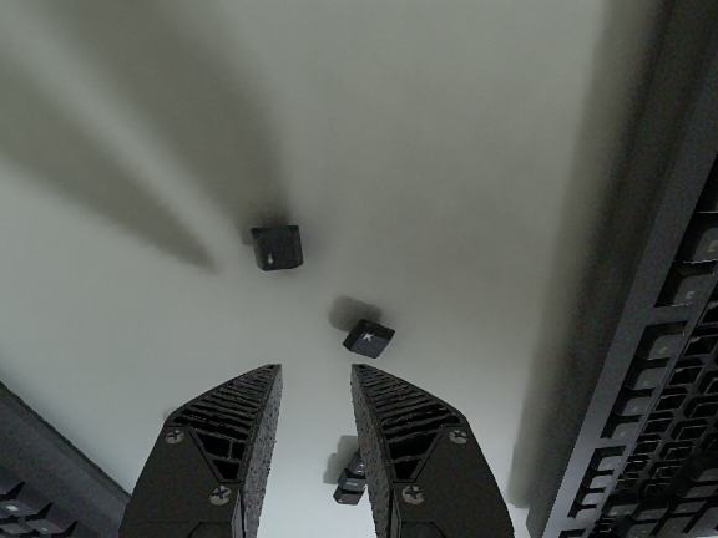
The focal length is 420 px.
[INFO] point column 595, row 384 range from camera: 0.189 meters
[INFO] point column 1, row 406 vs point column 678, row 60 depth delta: 0.065 meters
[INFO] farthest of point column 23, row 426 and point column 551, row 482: Point column 551, row 482
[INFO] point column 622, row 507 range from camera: 0.255 meters
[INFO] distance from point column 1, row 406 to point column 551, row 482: 0.289 meters
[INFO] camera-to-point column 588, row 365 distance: 0.188 meters
